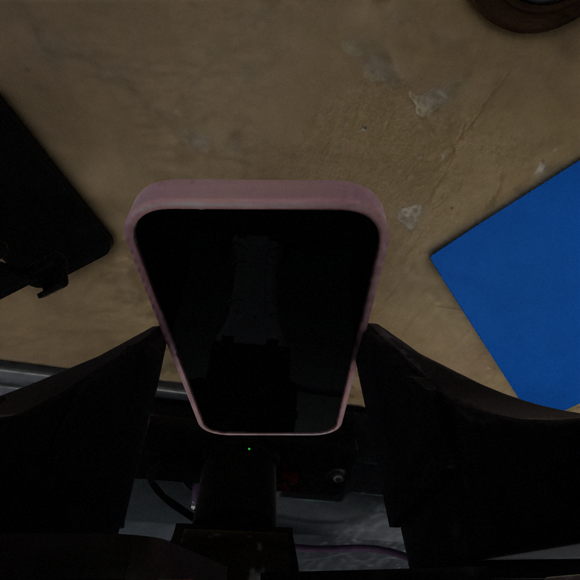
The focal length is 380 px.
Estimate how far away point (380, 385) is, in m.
0.121
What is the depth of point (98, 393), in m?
0.100
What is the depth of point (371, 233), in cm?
10.6
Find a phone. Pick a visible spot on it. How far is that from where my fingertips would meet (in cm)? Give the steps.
Where the fingertips would meet: at (264, 318), depth ≈ 14.7 cm
Phone: at (287, 330), depth ≈ 13.8 cm
Ahead = object depth - fingertip depth = 13.8 - 14.7 = -0.9 cm
Right of the fingertips ≈ 0.9 cm
Down from the fingertips ≈ 0.4 cm
Total distance = √(ahead² + right² + down²) = √((-0.9)² + 0.9² + 0.4²) = 1.3 cm
